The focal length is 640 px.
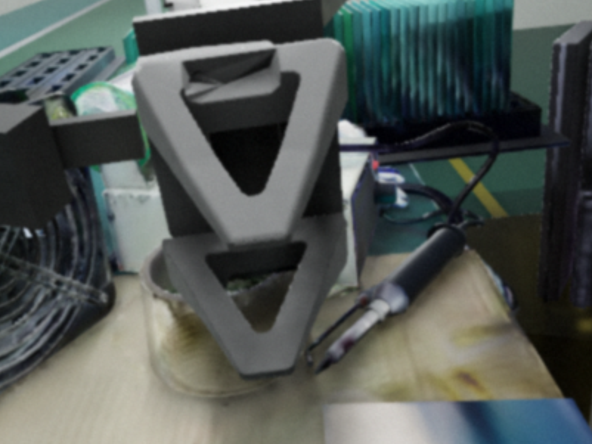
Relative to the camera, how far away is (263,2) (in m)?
0.214

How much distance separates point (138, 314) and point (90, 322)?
0.107 feet

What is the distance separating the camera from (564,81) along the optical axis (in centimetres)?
105.3

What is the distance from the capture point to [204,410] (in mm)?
360

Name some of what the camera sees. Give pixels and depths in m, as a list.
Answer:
- black handled soldering iron [399,297]: 0.411 m
- boards [470,44]: 0.646 m

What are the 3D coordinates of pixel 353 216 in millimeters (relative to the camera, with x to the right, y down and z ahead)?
(38, -5, 429)

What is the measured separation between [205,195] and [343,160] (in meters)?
0.330

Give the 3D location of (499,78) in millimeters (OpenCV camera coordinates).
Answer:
(207, -147, 656)

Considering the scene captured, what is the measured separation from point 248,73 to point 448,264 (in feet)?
0.985

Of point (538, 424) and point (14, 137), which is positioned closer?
point (14, 137)

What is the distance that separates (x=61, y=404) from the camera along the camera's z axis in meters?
0.372

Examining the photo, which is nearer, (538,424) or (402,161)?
(538,424)

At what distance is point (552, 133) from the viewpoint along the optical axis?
27.40 inches

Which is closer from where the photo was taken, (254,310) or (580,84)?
(254,310)

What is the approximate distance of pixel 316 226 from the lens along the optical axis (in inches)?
9.16

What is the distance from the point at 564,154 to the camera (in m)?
1.103

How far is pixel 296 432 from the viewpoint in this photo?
341 millimetres
